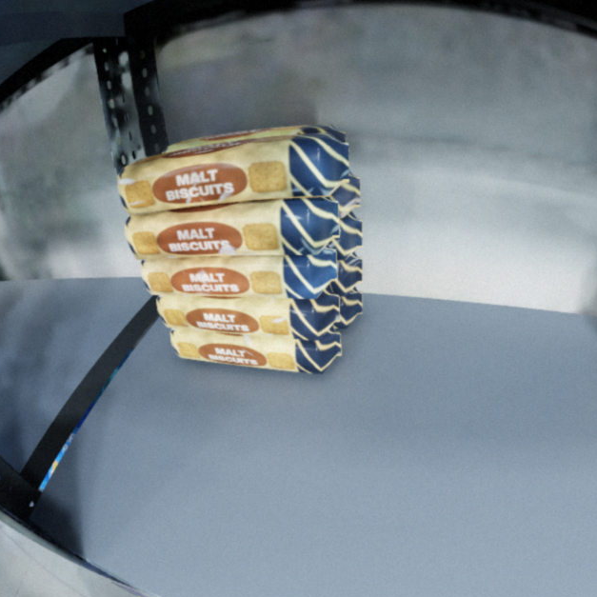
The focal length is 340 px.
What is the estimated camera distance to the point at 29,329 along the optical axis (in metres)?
0.438

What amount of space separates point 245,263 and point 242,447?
0.155 m

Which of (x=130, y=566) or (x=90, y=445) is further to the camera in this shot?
(x=90, y=445)

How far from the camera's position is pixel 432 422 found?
0.268 metres

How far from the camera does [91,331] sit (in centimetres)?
40.8

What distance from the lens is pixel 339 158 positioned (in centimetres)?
23.1

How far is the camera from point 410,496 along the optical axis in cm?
21.4

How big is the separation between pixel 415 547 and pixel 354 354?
0.671 ft

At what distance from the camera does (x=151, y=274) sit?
299 millimetres

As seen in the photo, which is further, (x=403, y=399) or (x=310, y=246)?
(x=403, y=399)

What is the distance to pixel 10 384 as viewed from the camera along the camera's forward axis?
1.101ft

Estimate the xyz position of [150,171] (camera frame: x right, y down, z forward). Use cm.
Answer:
(-11.3, -9.7, 23.3)

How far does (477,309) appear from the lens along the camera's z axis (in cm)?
39.2

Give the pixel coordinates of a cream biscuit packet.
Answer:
(293,171)

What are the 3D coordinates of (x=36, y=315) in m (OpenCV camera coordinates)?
(-0.453, 0.018, 0.471)

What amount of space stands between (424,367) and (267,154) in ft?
0.812

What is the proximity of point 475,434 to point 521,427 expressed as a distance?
0.157ft
